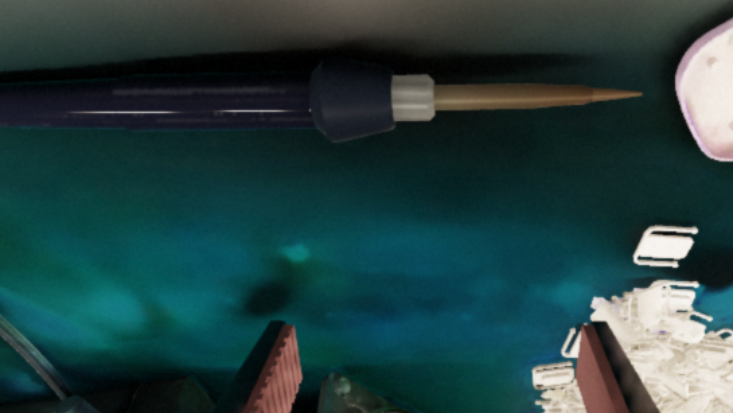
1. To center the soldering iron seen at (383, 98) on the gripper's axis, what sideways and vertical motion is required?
0.014 metres left and 0.069 metres up to line up with the soldering iron.
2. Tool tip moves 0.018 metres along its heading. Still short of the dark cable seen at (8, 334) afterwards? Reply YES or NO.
YES
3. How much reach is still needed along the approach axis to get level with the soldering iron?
0.005 metres or so.
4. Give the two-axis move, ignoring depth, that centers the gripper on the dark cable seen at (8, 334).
That's 0.172 metres left and 0.029 metres down.
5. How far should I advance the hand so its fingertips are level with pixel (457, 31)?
0.023 metres more.
